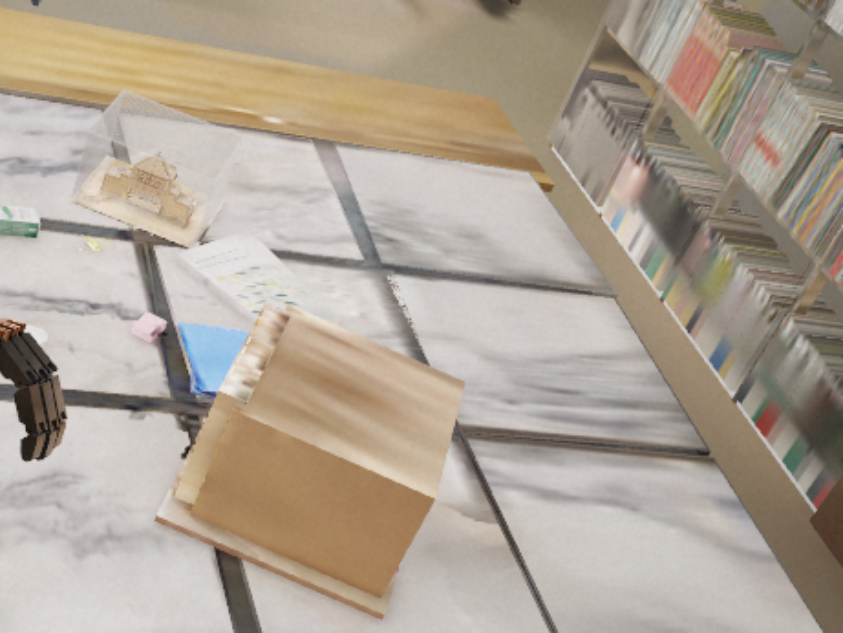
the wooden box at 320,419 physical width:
39 centimeters.
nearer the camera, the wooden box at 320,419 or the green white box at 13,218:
The wooden box.
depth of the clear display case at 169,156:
301 centimeters.
